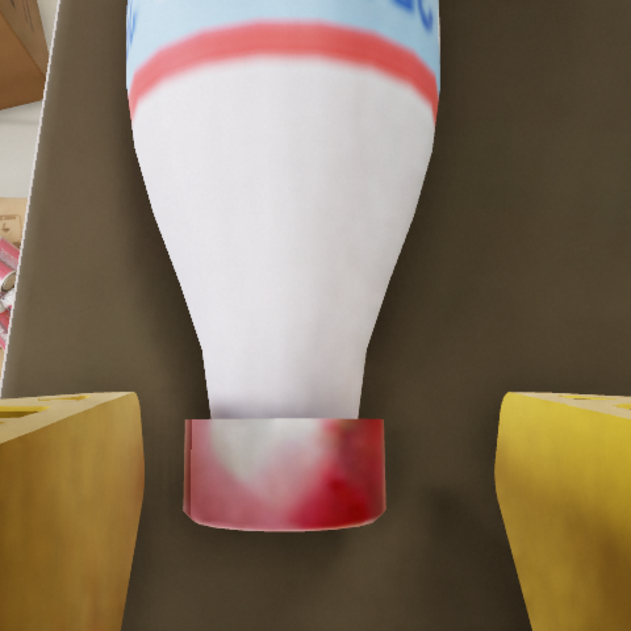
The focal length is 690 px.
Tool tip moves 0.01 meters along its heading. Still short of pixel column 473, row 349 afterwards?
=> Yes
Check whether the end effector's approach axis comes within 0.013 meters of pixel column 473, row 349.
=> No
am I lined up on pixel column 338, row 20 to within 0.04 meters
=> No
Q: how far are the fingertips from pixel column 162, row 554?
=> 0.04 meters
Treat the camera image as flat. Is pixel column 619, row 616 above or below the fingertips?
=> Below
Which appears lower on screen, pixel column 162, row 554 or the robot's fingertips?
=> Pixel column 162, row 554
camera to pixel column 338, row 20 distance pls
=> 0.08 meters
